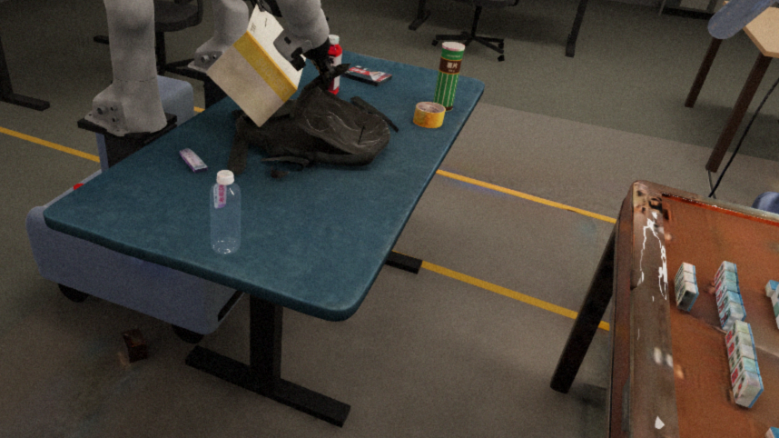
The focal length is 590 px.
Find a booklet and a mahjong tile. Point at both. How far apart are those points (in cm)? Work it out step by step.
Booklet: at (251, 83), depth ≈ 151.3 cm
Mahjong tile: at (746, 383), depth ≈ 93.2 cm
Difference in the image plane ≈ 104.6 cm
Depth difference = 151.3 - 93.2 = 58.1 cm
Straight-line distance = √(difference in the image plane² + depth difference²) = √(104.6² + 58.1²) = 119.7 cm
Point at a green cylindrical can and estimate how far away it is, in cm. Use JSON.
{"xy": [451, 58], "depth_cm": 178.4}
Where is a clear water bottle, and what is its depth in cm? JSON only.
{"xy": [221, 203], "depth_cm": 111.1}
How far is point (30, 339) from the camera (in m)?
1.994
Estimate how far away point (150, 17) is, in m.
1.388
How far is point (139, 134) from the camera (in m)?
1.566
